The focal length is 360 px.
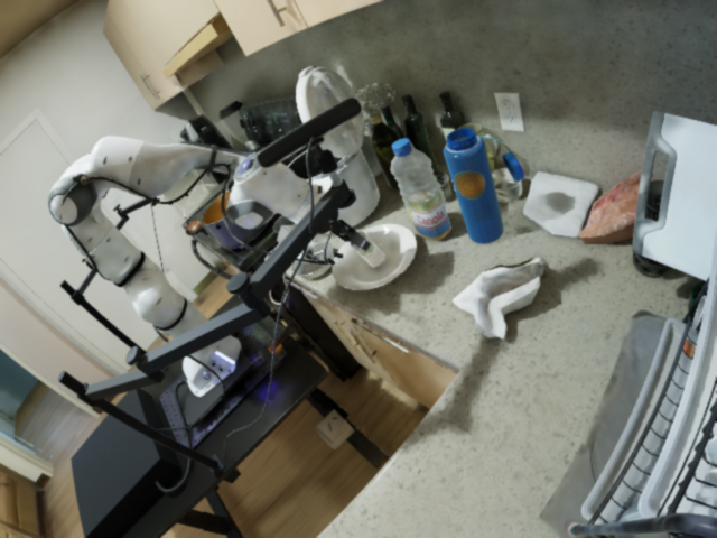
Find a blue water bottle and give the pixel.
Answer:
(471, 163)

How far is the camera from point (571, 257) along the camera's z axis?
70.0 cm

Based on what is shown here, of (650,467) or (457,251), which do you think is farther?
(457,251)

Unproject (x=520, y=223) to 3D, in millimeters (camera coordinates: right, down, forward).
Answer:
(406, -114, 832)

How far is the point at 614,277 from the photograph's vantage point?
61.7 cm

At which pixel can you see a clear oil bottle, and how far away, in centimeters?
[413,194], 82.5 centimeters

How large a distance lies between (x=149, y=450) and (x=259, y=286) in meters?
0.78

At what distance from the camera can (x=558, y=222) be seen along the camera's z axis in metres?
0.76

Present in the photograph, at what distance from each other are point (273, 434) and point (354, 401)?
0.47m

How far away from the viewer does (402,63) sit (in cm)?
93.7

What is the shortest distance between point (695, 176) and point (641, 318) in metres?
0.29

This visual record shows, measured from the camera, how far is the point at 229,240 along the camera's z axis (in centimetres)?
117.2

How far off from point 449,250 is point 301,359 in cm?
49.8

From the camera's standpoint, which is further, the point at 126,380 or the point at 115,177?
the point at 115,177

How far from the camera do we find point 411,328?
0.76m

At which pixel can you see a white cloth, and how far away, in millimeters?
[502,289], 670 millimeters

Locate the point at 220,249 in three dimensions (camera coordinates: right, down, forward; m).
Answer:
(-0.524, -0.074, 1.288)

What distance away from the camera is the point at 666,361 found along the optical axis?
435 mm

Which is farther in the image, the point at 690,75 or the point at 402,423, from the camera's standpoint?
the point at 402,423

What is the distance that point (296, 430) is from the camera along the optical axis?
5.369ft
